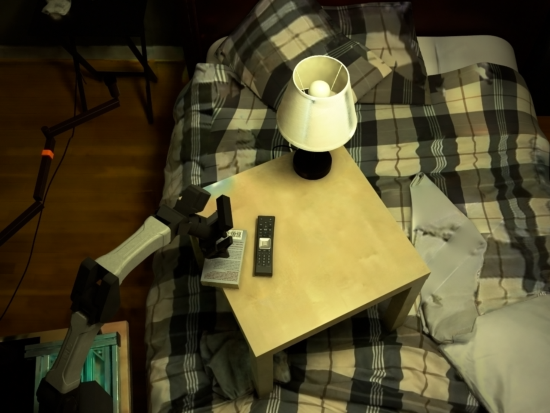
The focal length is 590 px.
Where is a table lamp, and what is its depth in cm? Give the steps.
Location: (304, 111)
Edge pixels: (276, 124), (355, 110)
Size in the image = sqrt((355 - 276)**2 + (124 - 110)**2) = 80 px
True size ~ 21.7 cm
Distance = focal length * true size / size in the image = 590 * 21.7 / 80 = 160.0 cm
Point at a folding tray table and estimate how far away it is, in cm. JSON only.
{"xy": [55, 25], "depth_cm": 275.5}
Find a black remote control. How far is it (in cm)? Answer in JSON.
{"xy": [266, 266], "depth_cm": 165.6}
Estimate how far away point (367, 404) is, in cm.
185.8
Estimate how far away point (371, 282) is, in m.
1.66
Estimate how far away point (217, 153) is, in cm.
236.6
